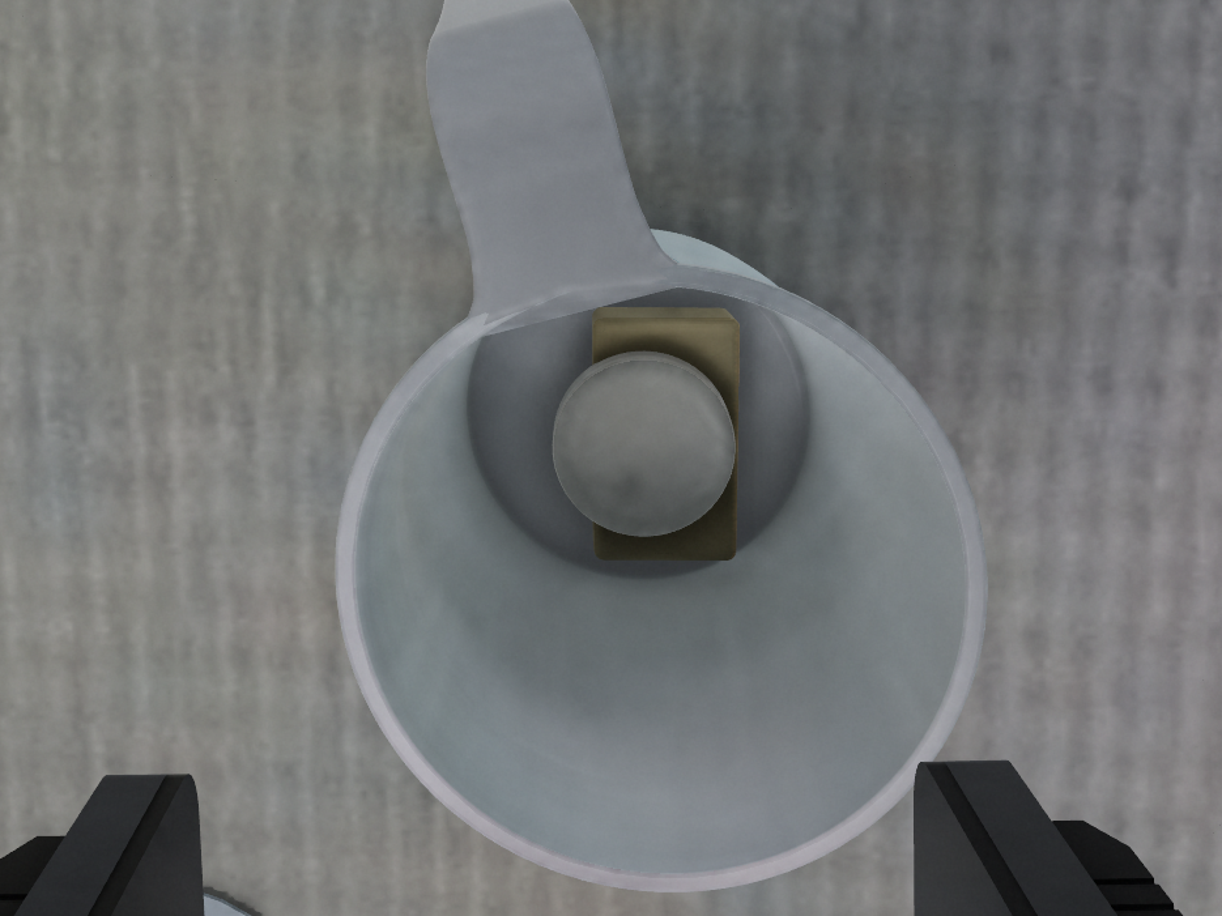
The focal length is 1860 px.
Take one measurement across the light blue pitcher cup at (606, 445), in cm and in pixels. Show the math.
Physical span: about 7.1 cm
Edges: (349, 659), (791, 292)
Apparent span = sqrt((791 - 349)^2 + (659 - 292)^2) = 575 px
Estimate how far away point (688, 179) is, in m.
0.325
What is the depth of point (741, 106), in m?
0.323
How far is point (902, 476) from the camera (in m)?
0.249
